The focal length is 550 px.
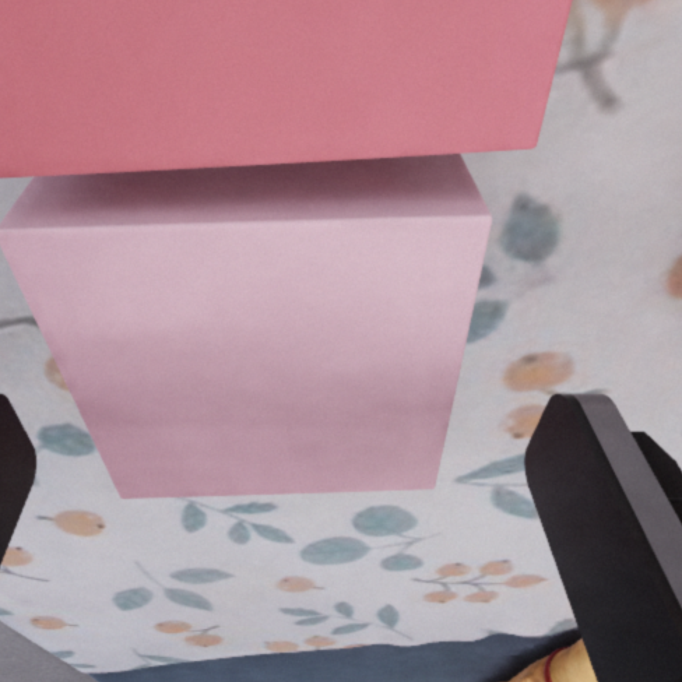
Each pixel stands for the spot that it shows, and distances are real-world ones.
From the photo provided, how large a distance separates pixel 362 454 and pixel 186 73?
7.8cm

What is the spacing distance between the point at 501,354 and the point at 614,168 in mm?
72

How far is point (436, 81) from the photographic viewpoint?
0.06 metres

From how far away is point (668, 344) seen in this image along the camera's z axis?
198mm

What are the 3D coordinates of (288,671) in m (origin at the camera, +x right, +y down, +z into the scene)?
(-0.042, 0.247, 0.431)

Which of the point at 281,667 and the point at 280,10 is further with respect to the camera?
the point at 281,667

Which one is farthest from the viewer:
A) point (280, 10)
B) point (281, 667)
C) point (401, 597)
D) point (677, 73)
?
point (281, 667)

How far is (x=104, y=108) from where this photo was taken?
2.32 inches

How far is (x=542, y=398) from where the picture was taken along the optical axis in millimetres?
217

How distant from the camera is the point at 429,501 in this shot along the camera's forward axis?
26.5 centimetres

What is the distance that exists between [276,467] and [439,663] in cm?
38.9

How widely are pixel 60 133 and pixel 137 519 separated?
23.8 cm

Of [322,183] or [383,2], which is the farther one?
[322,183]

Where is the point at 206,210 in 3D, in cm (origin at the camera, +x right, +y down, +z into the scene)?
(-1.9, -1.8, 7.4)

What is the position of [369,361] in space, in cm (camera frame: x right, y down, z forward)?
(0.4, 0.3, 9.3)

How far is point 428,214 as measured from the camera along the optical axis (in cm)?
7.4

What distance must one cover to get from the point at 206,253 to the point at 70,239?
0.02 m

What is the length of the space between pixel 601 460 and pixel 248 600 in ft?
1.00

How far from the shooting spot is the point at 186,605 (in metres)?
0.34

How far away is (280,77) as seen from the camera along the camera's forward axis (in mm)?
58

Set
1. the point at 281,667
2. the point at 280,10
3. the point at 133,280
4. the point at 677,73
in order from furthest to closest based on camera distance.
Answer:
the point at 281,667
the point at 677,73
the point at 133,280
the point at 280,10

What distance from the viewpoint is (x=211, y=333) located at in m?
0.09
